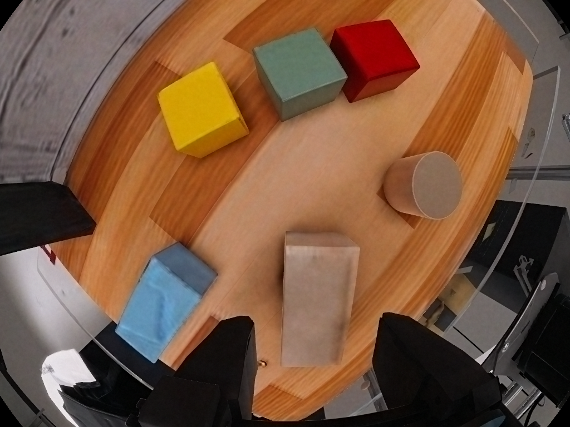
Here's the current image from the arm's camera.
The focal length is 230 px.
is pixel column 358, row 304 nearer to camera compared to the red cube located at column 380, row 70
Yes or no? No.
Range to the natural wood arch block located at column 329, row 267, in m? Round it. ~0.09 meters.
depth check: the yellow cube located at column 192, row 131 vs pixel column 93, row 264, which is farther Pixel column 93, row 264.
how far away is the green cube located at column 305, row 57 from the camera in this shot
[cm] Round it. ~8 centimeters.
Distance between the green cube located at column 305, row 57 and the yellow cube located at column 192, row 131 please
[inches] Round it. ~2 inches.
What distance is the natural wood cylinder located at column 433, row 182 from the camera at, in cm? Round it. ~8 centimeters.
